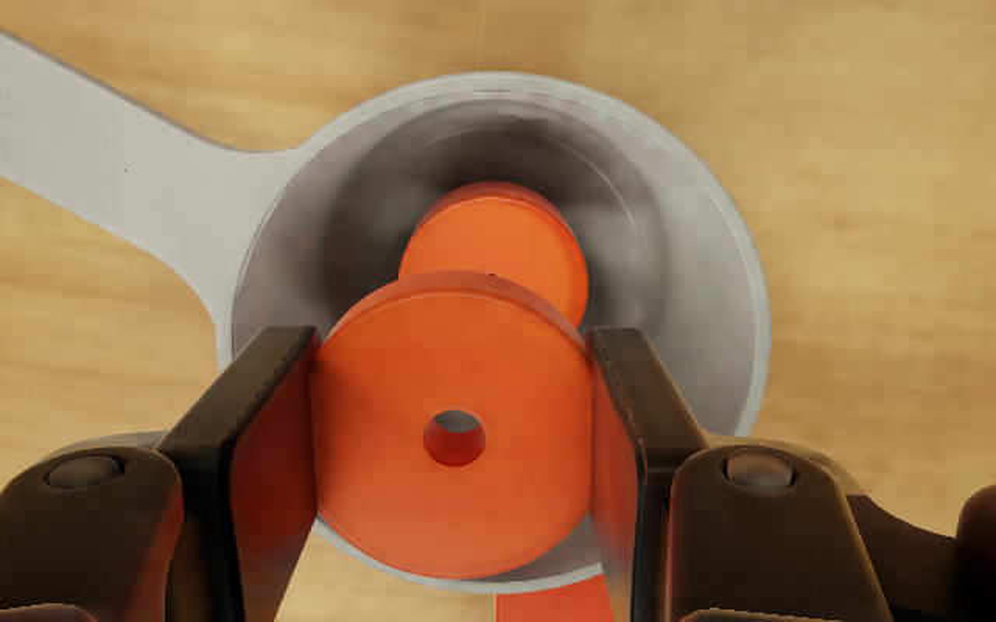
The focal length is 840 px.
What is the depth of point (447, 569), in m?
0.103
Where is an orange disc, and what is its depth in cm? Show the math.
Position in the image: (511, 372)
Opposite edges: (451, 270), (451, 580)
Size in pixels = 580 − 270 = 310 px
Real size ≈ 3.8 cm
Distance from the camera = focal length × real size / size in pixels = 840 × 3.8 / 310 = 10.3 cm
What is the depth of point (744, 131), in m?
0.179
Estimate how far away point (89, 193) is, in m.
0.124
